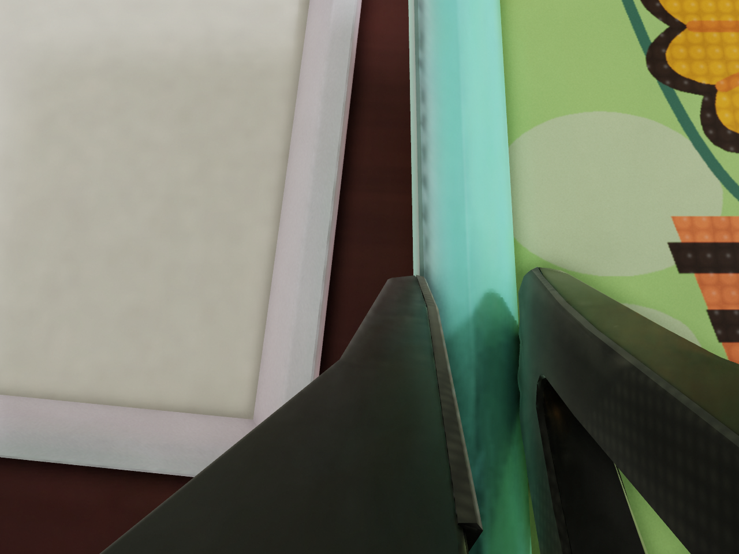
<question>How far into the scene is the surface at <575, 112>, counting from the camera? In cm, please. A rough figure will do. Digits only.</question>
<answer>11</answer>
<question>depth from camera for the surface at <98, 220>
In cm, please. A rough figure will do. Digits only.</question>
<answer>19</answer>
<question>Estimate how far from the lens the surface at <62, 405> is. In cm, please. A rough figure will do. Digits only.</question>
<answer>17</answer>
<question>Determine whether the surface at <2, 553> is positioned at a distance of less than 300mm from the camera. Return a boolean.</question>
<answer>true</answer>
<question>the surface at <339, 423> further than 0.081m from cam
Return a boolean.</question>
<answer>false</answer>
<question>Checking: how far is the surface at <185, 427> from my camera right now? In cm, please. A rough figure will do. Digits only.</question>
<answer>17</answer>
